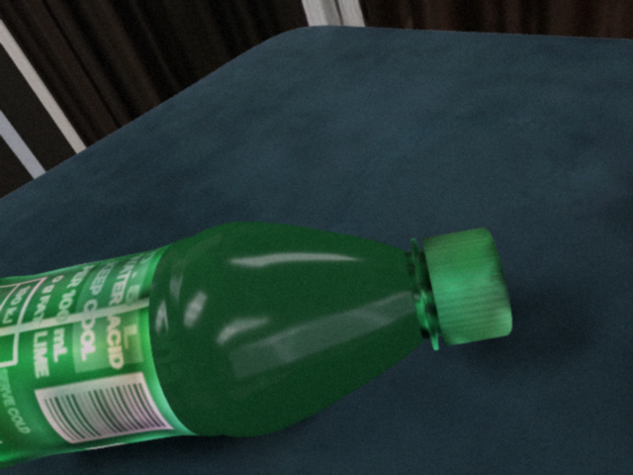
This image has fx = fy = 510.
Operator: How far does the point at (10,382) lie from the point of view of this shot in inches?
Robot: 5.4 inches
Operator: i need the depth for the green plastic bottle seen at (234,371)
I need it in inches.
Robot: 4.9 inches
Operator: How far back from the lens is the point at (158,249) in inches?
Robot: 5.9 inches
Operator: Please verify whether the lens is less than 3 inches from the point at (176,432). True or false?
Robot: False
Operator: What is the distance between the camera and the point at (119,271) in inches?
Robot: 5.7 inches
